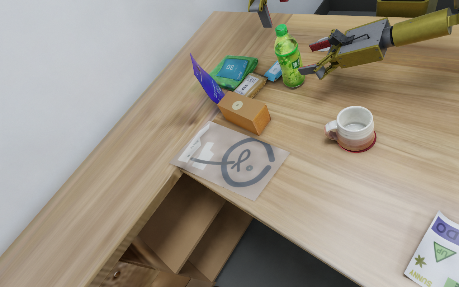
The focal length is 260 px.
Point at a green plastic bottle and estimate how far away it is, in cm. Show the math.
Pixel: (285, 55)
Edge pixels: (278, 62), (300, 55)
Size in pixels = √((300 − 278)² + (62 − 55)²) = 23 px
Actual size ≈ 6.5 cm
Depth = focal length × actual size / size in pixels = 260 × 6.5 / 23 = 73.5 cm
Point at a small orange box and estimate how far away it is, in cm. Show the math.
Pixel: (239, 109)
Edge pixels: (221, 99), (268, 123)
Size in pixels = √((268 − 221)² + (123 − 99)²) = 53 px
Actual size ≈ 16.2 cm
Depth = focal length × actual size / size in pixels = 260 × 16.2 / 53 = 79.5 cm
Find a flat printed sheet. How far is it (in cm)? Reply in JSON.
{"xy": [221, 146], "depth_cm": 79.0}
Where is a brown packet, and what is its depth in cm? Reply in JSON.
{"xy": [256, 80], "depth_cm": 84.4}
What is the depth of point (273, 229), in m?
0.603
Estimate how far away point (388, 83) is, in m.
0.684
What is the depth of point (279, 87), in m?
0.830
